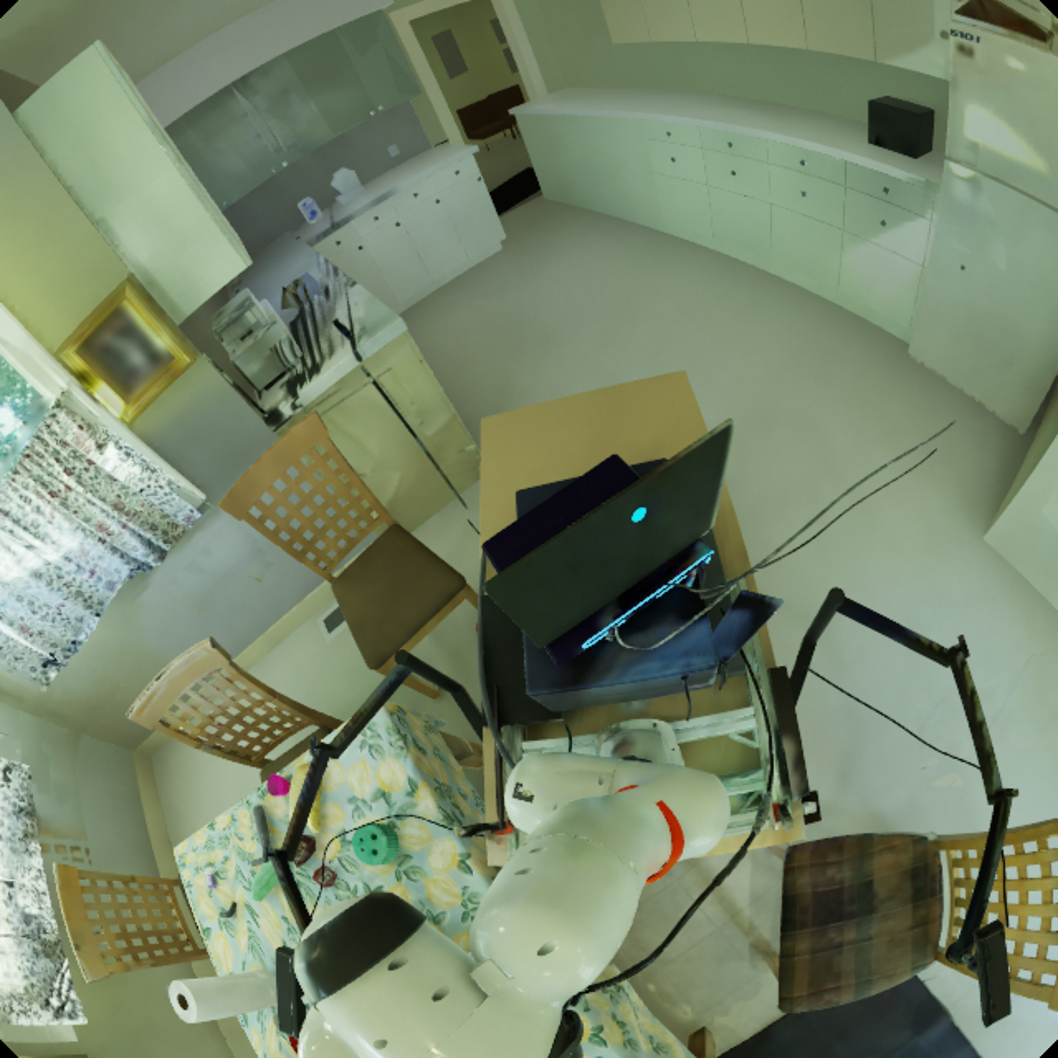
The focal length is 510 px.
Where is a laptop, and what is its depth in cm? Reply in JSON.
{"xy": [577, 571], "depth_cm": 66.8}
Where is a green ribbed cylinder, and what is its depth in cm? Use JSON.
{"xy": [376, 848], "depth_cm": 87.5}
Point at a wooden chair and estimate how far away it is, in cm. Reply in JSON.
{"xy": [837, 939], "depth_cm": 73.4}
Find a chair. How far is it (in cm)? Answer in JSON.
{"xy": [379, 604], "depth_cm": 157.3}
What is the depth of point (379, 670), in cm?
152.7
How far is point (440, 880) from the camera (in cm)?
84.2
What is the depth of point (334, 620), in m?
2.191
